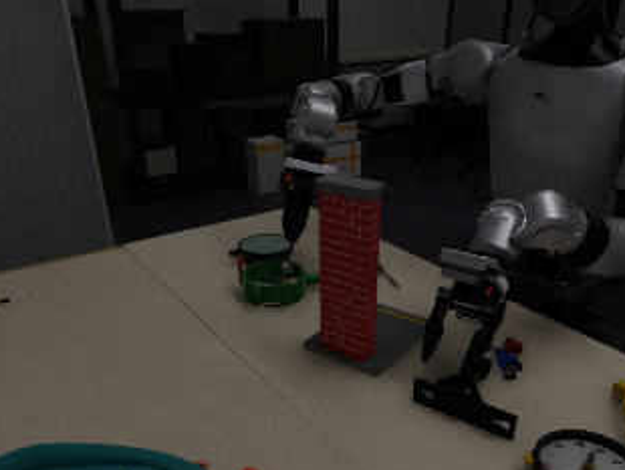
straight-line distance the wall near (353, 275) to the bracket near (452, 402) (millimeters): 176
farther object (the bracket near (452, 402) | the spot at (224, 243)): spot at (224, 243)
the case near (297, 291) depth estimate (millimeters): 868
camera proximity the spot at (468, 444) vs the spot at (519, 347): spot at (468, 444)
